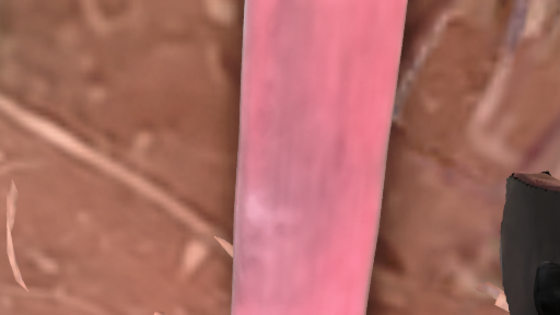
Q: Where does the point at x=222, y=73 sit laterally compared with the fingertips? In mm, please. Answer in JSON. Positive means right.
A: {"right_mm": -11}
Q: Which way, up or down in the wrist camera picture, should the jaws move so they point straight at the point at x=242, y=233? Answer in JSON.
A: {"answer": "down"}
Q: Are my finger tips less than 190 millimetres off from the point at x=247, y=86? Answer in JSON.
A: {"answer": true}
